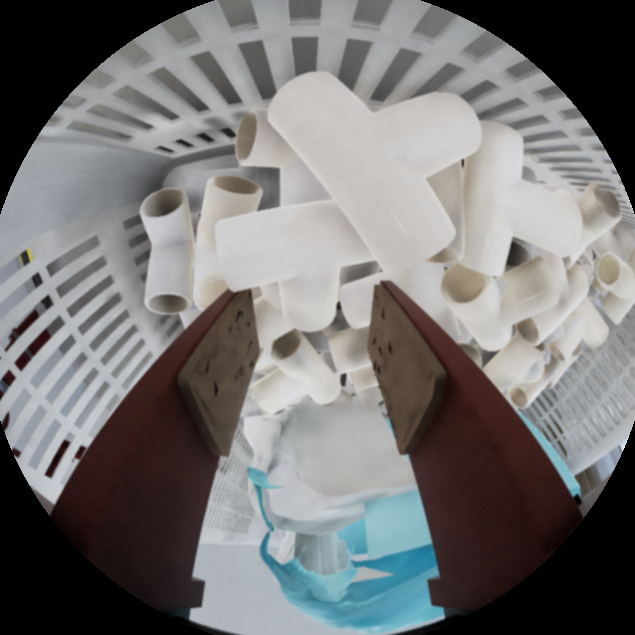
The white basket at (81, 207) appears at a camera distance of 44 mm.
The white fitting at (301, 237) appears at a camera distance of 47 mm.
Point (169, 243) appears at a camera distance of 69 mm.
